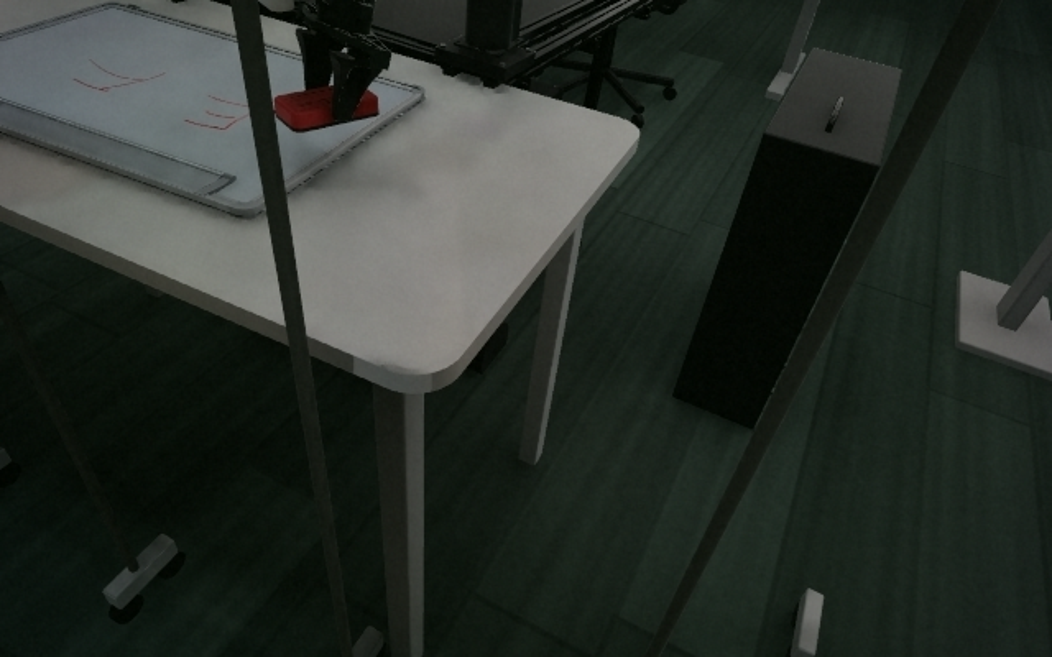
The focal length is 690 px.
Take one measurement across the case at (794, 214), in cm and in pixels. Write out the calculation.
Actual size ≈ 84.2 cm
Edge pixels: (712, 413), (859, 59)
Apparent size = √((859 − 712)² + (413 − 59)²) = 383 px
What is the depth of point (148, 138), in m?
0.834
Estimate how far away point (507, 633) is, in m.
1.197
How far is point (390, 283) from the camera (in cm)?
69.1
